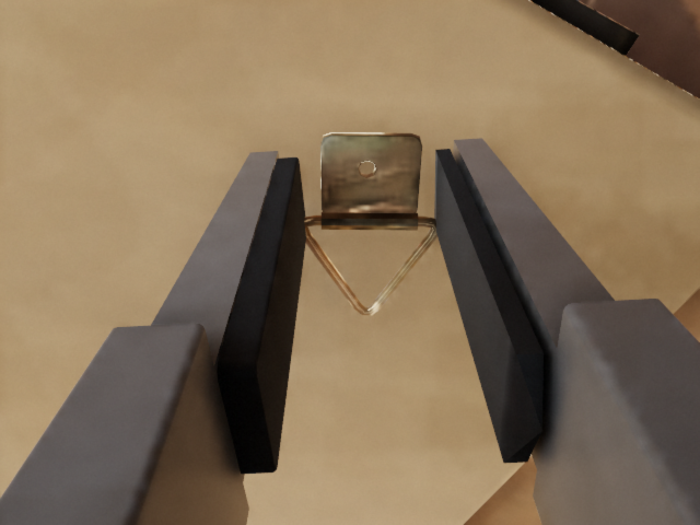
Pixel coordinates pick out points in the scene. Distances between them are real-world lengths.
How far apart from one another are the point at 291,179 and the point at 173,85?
70 mm

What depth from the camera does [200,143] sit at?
133mm

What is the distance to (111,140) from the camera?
0.135 meters

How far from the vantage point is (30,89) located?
131 mm

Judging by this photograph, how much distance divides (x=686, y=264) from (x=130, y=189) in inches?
5.39

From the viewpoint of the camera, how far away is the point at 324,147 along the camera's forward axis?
7.8 cm

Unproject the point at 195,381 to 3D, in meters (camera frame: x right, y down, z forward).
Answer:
(-0.010, 0.008, 0.037)

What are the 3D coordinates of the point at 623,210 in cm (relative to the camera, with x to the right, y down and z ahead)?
(6.3, -1.2, 13.0)

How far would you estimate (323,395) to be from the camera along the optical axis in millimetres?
167

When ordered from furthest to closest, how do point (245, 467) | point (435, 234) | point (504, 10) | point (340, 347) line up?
point (340, 347), point (504, 10), point (435, 234), point (245, 467)

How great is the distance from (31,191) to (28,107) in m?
0.022

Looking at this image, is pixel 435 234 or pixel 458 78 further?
pixel 458 78

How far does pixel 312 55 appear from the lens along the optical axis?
0.120 m

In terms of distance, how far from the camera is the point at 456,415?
0.166 m

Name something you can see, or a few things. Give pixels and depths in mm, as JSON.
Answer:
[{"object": "small metal bracket", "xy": [386, 188], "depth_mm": 81}]

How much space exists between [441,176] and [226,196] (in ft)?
0.093

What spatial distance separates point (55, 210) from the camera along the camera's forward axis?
0.146 m

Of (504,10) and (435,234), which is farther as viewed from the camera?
(504,10)
